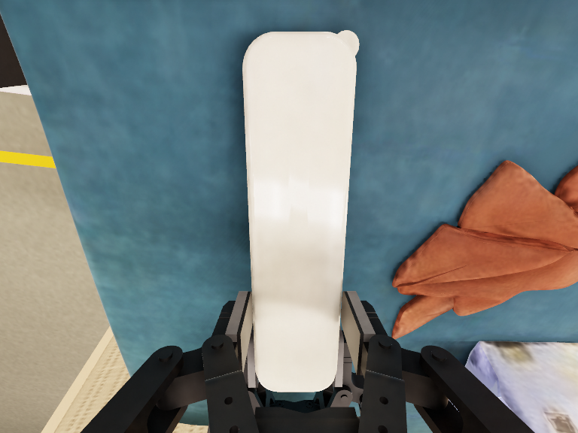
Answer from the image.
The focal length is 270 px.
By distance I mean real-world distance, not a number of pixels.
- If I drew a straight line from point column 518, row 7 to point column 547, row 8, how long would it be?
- Straight line: 1.4 cm.
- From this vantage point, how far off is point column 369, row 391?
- Point column 369, row 391 sits about 8.3 cm away.
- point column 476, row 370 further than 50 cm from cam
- No.
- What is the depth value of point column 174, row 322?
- Around 24.6 cm.
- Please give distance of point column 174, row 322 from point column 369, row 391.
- I get 21.2 cm.
